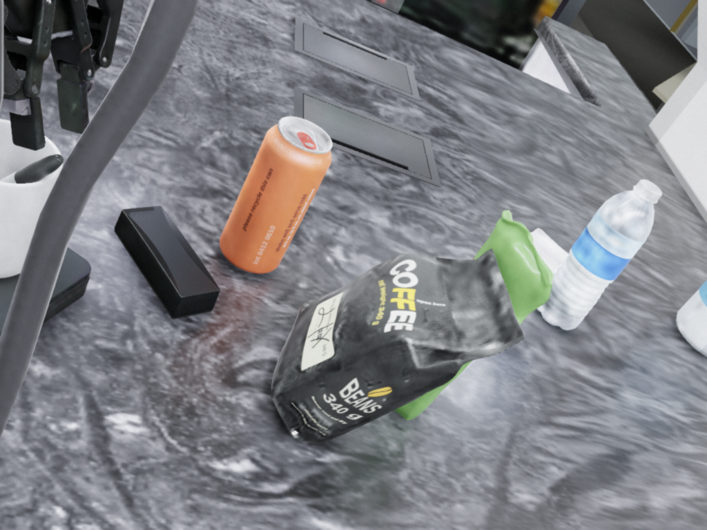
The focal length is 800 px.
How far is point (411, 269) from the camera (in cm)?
68.0
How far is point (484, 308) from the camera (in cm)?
65.8
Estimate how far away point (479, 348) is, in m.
0.607
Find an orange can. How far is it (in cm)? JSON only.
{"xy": [248, 232], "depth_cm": 76.9}
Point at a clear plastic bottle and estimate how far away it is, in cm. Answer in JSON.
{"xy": [602, 250], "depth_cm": 91.5}
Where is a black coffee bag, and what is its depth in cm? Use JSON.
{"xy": [382, 351], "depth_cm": 61.9}
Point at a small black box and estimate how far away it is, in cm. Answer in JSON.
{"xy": [145, 240], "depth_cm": 73.0}
